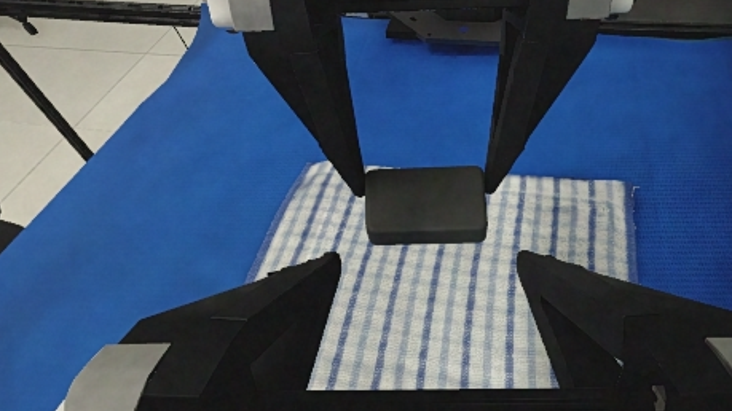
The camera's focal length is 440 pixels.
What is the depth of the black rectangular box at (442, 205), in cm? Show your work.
Actual size: about 5.3 cm
Edge pixels: (365, 207), (486, 204)
Size in the image = sqrt((486 - 365)^2 + (207 - 204)^2) = 121 px
Depth = focal length * actual size / size in the image = 440 * 5.3 / 121 = 19.3 cm
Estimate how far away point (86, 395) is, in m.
0.08
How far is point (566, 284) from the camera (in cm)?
12.2
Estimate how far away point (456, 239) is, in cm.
19.1
